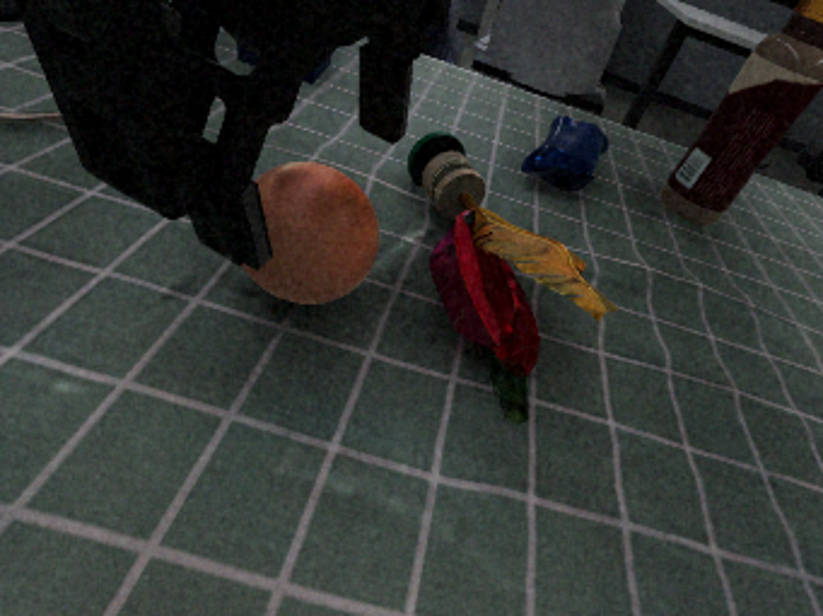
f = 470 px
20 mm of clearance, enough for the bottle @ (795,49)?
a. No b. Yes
a

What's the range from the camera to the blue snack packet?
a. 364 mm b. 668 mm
a

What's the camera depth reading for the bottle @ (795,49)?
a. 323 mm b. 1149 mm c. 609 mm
a

